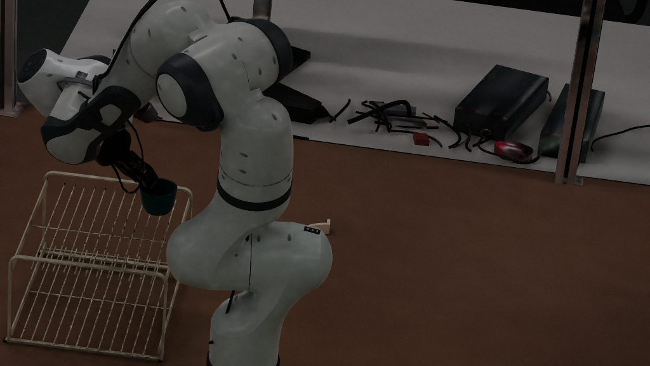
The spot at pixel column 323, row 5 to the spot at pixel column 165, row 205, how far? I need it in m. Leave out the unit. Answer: 1.33
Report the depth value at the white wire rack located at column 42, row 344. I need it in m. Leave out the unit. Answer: 3.71
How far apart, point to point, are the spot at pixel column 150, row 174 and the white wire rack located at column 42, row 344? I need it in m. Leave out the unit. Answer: 0.34
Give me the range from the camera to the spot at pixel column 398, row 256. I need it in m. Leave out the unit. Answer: 4.09
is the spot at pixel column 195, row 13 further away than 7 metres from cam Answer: No.
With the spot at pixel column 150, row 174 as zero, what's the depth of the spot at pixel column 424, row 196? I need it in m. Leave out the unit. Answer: 0.58
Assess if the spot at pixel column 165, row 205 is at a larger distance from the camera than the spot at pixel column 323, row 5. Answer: No.
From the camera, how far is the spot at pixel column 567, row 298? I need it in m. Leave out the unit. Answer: 4.01
